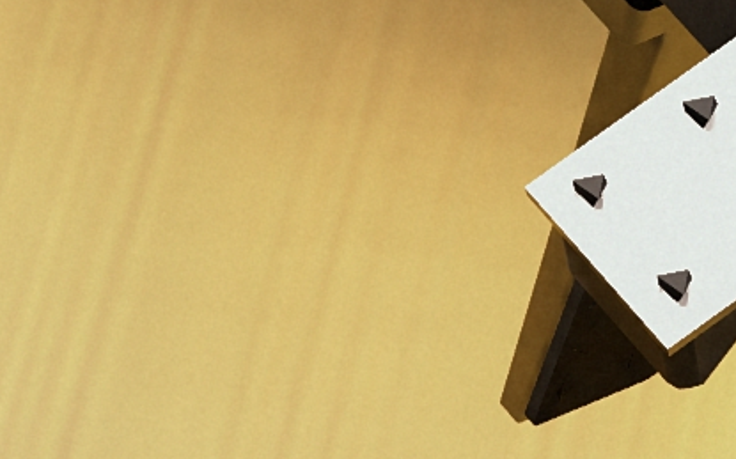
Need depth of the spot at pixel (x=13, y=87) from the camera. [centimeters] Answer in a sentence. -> By my estimate, the spot at pixel (x=13, y=87) is 107.8 centimeters from the camera.
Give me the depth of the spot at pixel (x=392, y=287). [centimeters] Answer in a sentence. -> The distance between the lens and the spot at pixel (x=392, y=287) is 105.3 centimeters.
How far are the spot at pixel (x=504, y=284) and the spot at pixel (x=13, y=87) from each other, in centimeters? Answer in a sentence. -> Measured in 3D, the distance from the spot at pixel (x=504, y=284) to the spot at pixel (x=13, y=87) is 8.6 centimeters.
